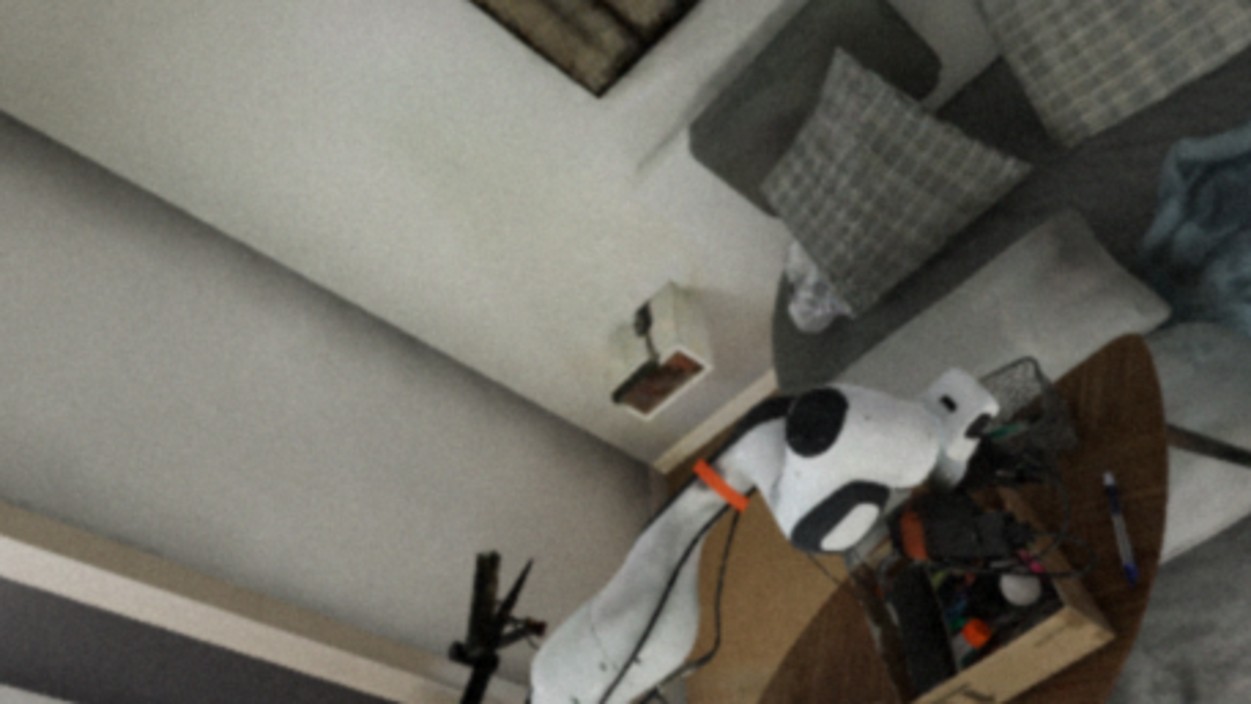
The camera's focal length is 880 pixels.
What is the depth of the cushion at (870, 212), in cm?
204.8
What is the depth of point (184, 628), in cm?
197.7
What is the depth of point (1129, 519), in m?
1.019
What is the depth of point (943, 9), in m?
2.298
